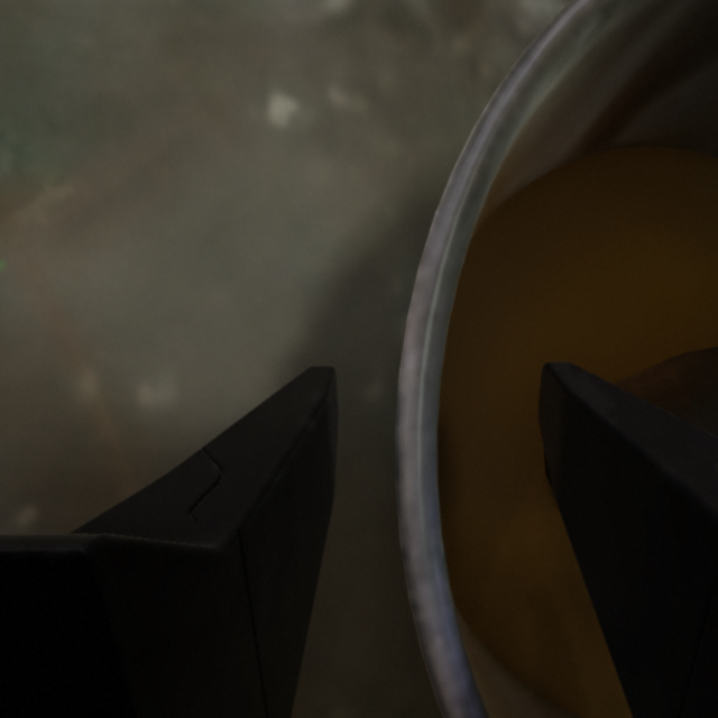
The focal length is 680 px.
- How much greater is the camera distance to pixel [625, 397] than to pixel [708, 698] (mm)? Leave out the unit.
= 26
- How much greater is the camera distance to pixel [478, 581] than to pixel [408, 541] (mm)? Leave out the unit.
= 63
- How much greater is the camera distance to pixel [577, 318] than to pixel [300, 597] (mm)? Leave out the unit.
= 75
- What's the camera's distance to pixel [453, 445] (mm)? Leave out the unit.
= 148
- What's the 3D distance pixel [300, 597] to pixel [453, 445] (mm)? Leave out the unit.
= 71
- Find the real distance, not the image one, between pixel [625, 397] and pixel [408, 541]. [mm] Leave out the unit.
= 34
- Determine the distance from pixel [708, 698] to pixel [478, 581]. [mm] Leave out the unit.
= 87
